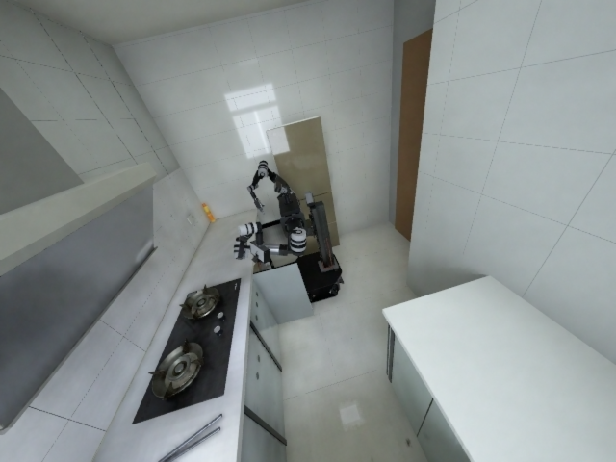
Is the black gas hob at (211,337) less than 2.5 metres from the camera? Write 1 for yes and 0 for no. 1
Depth of the pan support at (160,385) from the viewer? Use a full sentence. In camera coordinates, the pan support at (160,385) has a depth of 0.91 metres.
is the point at (287,303) further away than 1 metre from cam
Write 1 for yes and 0 for no. 1
how far past the point at (174,449) is the point at (212,378), depth-wise
Use a full sentence. The depth gap between the point at (174,449) and the farther point at (212,378) is 0.18 metres.
What depth would a depth sensor at the camera report for the cabinet door at (285,299)? Use a full sentence. From the lens, the cabinet door at (285,299) is about 1.73 metres away.
Camera-to-point at (233,320) range? Use a full sentence. Along the camera's viewing axis, the point at (233,320) is 1.15 metres out.
